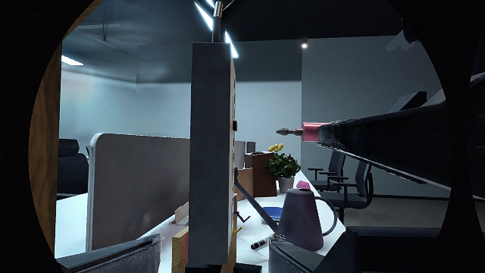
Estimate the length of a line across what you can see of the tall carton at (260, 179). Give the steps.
True span ≈ 27.0 cm
Edge pixels: (258, 151), (262, 197)
Apparent span = √((262 − 258)² + (197 − 151)²) = 46 px
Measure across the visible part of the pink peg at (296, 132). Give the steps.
True span ≈ 2.3 cm
Edge pixels: (276, 132), (315, 132)
Apparent span = 315 − 276 = 39 px
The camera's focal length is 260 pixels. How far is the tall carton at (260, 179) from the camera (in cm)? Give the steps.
Depth = focal length × true span ÷ apparent span = 260 × 27.0 ÷ 46 = 152.6 cm
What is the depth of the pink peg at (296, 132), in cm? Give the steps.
Depth = focal length × true span ÷ apparent span = 260 × 2.3 ÷ 39 = 15.3 cm
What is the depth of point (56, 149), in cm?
15.4
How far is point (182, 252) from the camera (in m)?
0.354
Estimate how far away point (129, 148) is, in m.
0.741
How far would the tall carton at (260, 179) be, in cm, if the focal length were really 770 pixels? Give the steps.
Depth = focal length × true span ÷ apparent span = 770 × 27.0 ÷ 46 = 452.0 cm
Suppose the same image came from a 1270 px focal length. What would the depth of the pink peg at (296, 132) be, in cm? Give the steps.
Depth = focal length × true span ÷ apparent span = 1270 × 2.3 ÷ 39 = 74.9 cm
